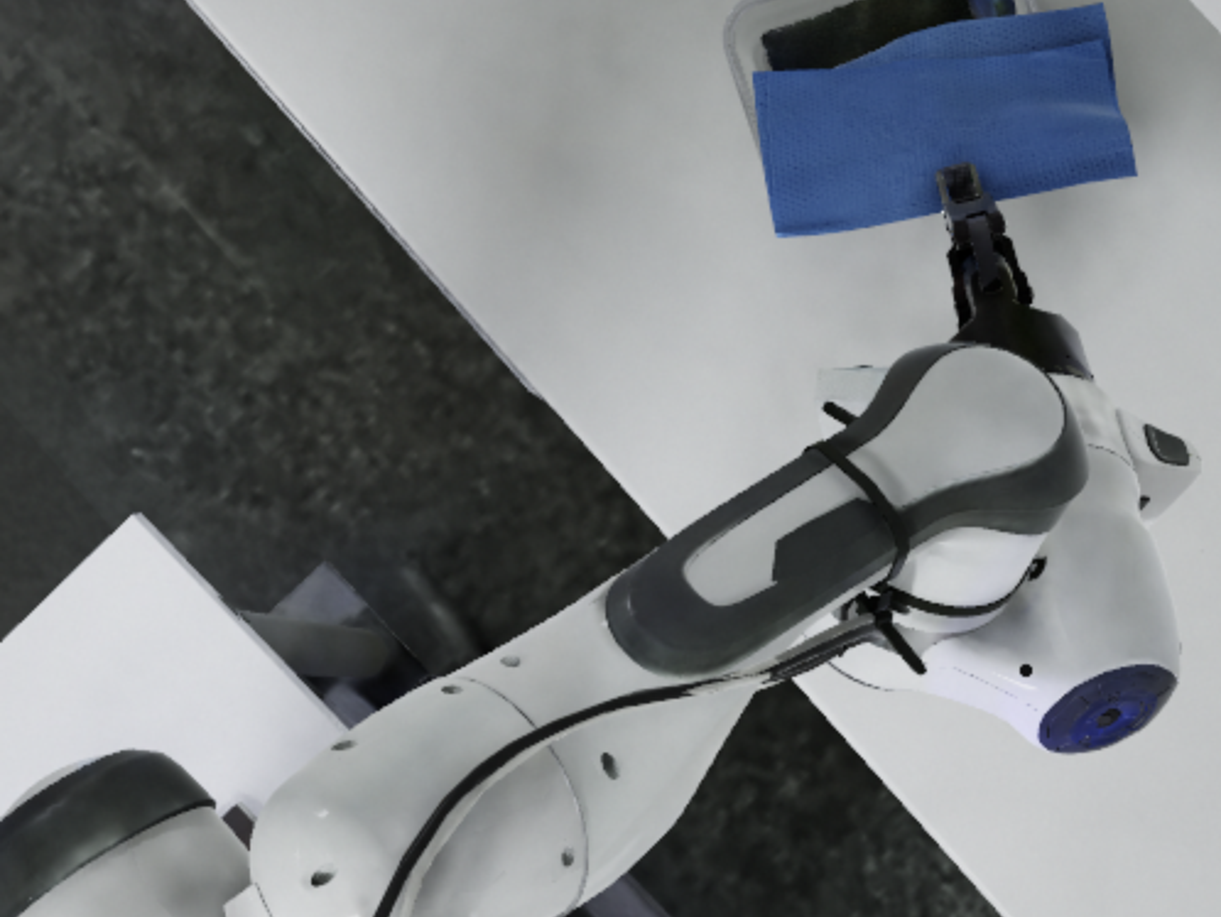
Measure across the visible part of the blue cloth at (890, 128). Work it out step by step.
Actual size ≈ 19.8 cm
Edge pixels: (760, 154), (1115, 85)
Size in the image = √((1115 - 760)² + (154 - 85)²) = 362 px
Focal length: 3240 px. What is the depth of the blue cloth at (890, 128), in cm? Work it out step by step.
Distance = focal length × actual size / size in the image = 3240 × 19.8 / 362 = 177.2 cm
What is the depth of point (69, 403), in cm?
275.3
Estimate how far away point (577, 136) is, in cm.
184.4
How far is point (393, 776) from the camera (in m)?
1.27
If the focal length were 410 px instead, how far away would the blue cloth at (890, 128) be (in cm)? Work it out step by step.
Distance = focal length × actual size / size in the image = 410 × 19.8 / 362 = 22.4 cm
